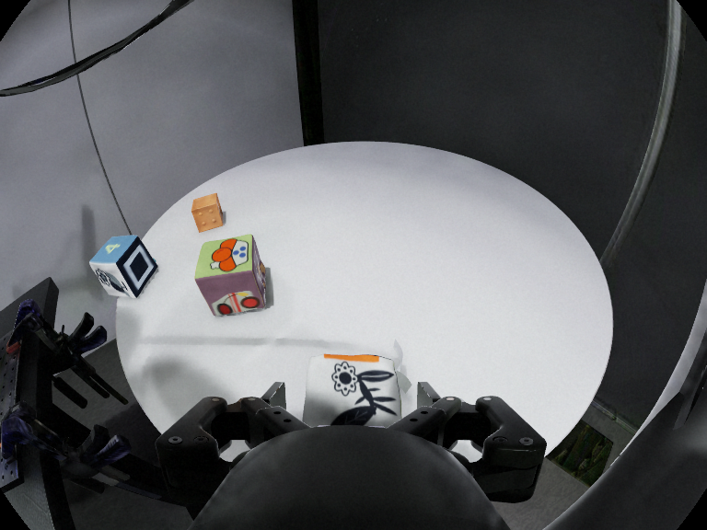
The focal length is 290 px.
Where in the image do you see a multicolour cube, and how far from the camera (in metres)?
[227,285], 0.326 metres

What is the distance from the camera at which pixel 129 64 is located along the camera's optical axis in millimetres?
659

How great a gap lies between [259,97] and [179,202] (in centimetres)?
78.5

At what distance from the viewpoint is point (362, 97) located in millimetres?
1135

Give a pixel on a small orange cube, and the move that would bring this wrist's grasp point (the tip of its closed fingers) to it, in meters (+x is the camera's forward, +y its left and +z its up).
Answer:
[206, 219], offset (0.334, 0.291, 0.178)

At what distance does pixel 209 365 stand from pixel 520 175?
3.120 feet

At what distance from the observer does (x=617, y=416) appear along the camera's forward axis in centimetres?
75.7

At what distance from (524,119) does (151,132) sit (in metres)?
1.345

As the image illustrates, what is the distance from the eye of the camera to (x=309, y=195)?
0.621 m

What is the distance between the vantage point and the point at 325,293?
0.394 m

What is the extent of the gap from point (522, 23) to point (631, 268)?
798mm

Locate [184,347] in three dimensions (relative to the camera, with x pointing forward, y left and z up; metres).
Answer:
(0.322, 0.221, -0.108)

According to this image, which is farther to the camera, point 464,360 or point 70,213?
point 70,213

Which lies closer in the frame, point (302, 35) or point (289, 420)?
point (289, 420)

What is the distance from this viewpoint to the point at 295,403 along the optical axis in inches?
10.76

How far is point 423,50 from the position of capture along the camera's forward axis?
801 millimetres

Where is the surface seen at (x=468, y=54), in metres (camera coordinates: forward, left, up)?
(0.697, -0.366, 0.672)

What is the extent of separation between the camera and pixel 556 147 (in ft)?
2.124

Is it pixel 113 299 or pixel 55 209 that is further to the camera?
pixel 113 299

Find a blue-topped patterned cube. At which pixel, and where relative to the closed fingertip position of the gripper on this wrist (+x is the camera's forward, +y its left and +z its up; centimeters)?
[131,257], offset (18.7, 36.0, 10.0)
